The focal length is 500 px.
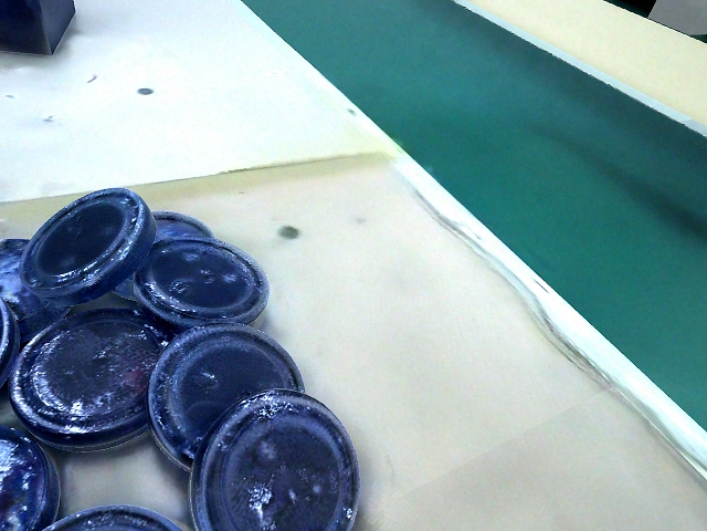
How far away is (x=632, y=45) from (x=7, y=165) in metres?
0.905

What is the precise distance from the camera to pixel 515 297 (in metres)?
0.314

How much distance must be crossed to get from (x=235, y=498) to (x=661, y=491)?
0.634 feet

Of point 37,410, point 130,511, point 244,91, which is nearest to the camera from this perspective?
point 130,511

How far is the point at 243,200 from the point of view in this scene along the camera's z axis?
1.123 ft

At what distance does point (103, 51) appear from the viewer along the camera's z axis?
483 millimetres

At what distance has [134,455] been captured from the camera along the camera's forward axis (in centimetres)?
20.3

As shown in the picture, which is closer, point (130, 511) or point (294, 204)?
point (130, 511)

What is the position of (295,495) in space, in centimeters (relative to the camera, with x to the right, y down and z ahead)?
(-2.1, 8.2, 18.0)

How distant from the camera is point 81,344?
8.40 inches

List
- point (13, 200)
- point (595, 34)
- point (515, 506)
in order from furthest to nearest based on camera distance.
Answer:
point (595, 34), point (13, 200), point (515, 506)

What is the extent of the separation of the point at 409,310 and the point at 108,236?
162mm

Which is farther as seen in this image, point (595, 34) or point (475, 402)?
point (595, 34)

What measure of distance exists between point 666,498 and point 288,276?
0.217 m

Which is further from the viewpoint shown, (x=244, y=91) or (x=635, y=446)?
(x=244, y=91)

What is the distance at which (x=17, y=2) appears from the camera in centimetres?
42.5

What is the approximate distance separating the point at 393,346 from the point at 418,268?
69mm

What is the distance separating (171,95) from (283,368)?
32.0cm

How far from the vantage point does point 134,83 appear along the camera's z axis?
1.456 feet

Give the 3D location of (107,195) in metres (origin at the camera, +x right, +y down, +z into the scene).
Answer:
(-0.124, -0.035, 0.252)

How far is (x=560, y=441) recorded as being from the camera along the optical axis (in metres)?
0.241

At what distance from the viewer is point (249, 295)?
24.6 centimetres

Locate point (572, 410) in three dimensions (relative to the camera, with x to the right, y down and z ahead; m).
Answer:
(0.112, 0.074, 0.256)
